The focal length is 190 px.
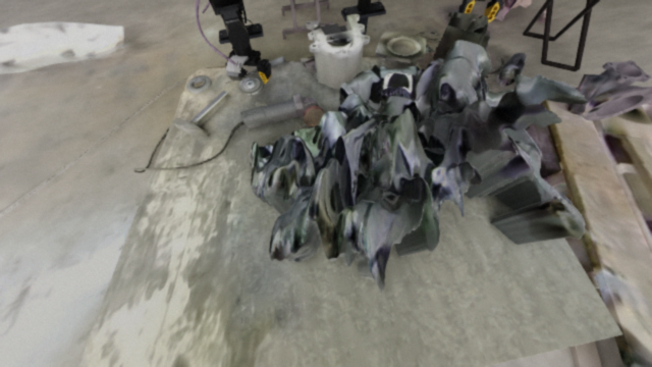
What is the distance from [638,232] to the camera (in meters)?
0.498

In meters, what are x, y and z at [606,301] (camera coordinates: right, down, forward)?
(0.658, 0.276, 0.451)

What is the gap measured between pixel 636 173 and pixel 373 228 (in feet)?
2.906

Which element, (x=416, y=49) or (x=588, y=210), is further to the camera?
(x=416, y=49)

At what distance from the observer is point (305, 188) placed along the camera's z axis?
406 millimetres

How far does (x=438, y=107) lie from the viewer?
44.8cm

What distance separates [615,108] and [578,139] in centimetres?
15.7

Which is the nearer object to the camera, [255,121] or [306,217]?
[306,217]

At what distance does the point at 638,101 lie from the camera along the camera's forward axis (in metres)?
0.586

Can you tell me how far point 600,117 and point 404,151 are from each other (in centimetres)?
84.6

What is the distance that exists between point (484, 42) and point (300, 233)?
0.889m

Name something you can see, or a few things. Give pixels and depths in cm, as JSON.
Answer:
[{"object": "grey angle grinder", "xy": [281, 108], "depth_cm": 65.4}]

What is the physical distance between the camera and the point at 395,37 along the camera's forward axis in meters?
0.724

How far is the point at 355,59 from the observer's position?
0.661 metres

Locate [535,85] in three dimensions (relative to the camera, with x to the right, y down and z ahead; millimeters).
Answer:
(257, -120, 235)

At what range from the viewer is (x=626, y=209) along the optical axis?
0.524 m

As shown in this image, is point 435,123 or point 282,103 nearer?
point 435,123

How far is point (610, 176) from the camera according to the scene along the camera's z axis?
1.854ft
